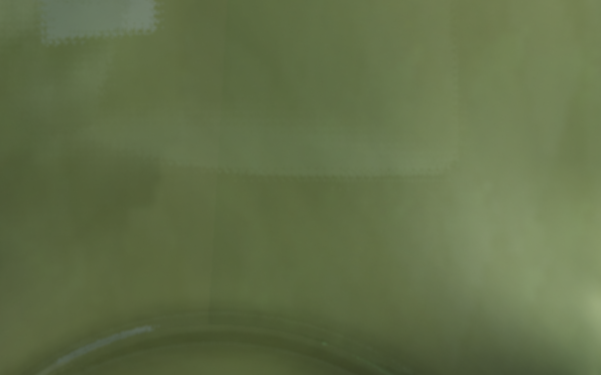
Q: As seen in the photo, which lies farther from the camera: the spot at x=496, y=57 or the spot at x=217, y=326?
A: the spot at x=217, y=326
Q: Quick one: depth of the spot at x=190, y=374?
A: about 8.7 cm
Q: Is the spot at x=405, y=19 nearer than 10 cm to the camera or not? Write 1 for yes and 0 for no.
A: 1
